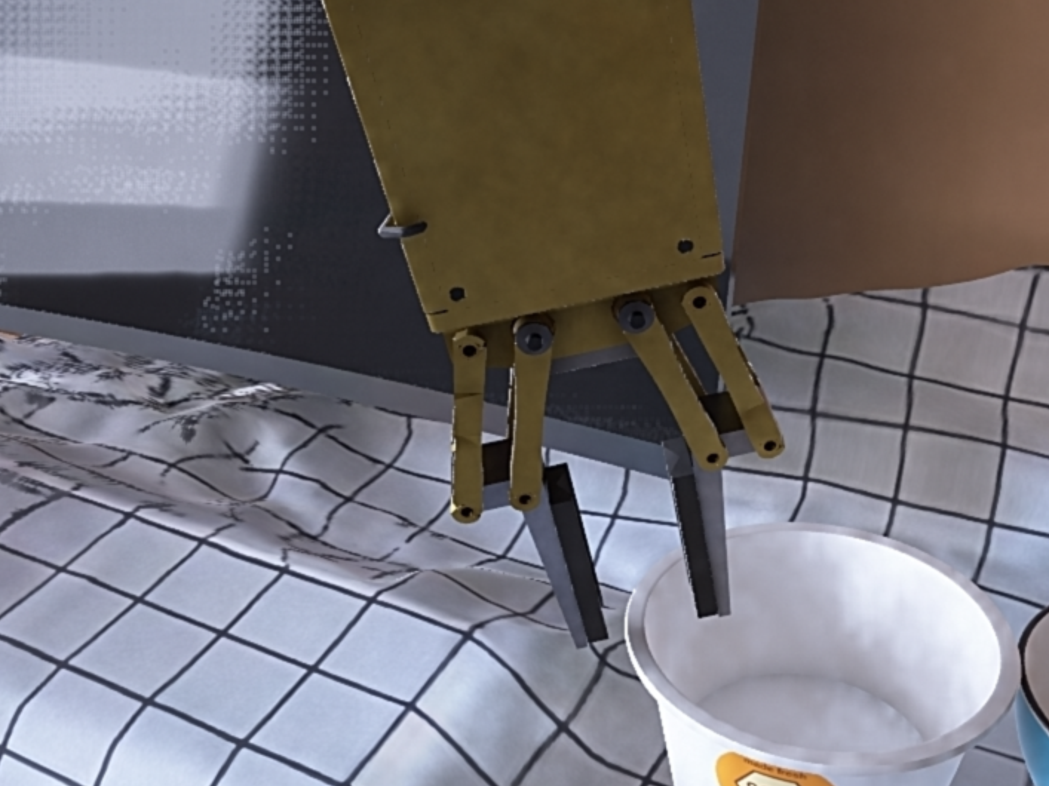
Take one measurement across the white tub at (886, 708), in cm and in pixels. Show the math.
Real size ≈ 13.5 cm
Edges: (641, 580), (949, 785)
Size in pixels = √((949 − 641)² + (785 − 580)²) = 370 px
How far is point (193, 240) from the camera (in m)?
0.558
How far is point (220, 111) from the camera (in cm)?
53.2
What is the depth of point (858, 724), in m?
0.454
